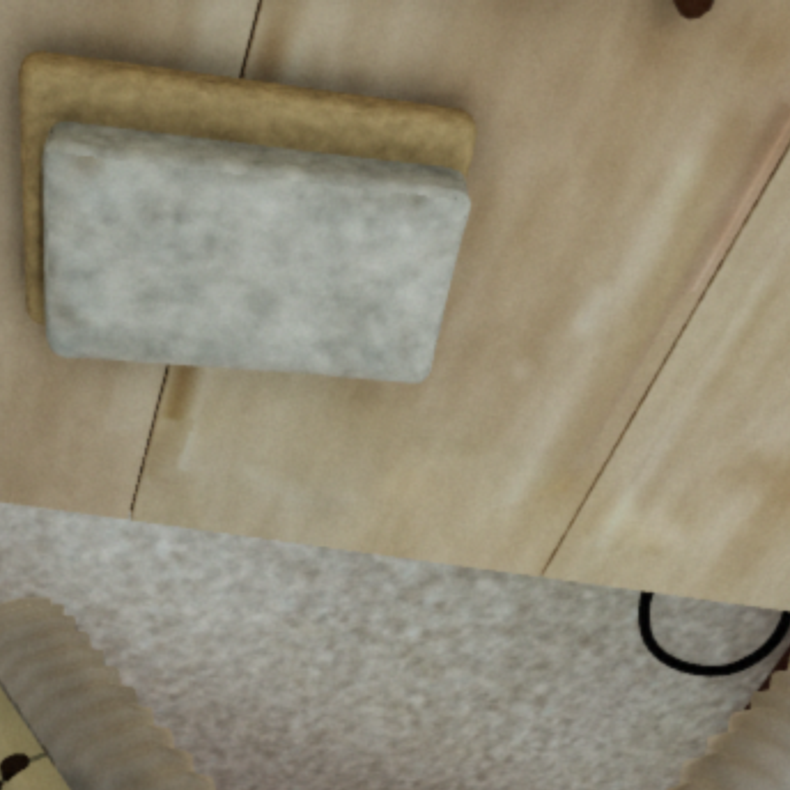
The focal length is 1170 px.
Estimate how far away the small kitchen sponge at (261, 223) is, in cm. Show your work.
Actual size ≈ 11.3 cm
Endpoints: (23, 201), (461, 242)
Apparent size = √((461 − 23)² + (242 − 201)²) = 440 px
Depth = focal length × actual size ÷ apparent size = 1170 × 11.3 ÷ 440 = 30.0 cm
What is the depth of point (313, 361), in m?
0.329
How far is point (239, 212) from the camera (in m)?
0.294
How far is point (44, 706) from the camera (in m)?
0.139
